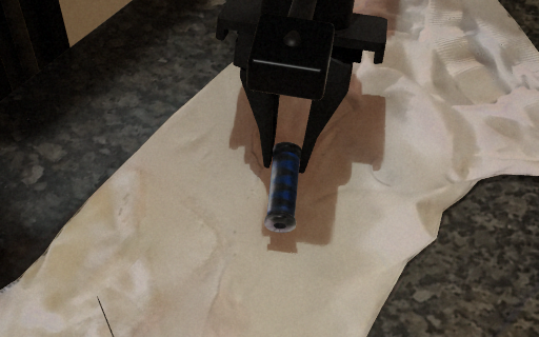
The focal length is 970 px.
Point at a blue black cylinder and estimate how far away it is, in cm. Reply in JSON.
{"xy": [274, 221], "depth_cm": 61.4}
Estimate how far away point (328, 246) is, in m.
0.651
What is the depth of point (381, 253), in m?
0.649
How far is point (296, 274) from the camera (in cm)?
64.0
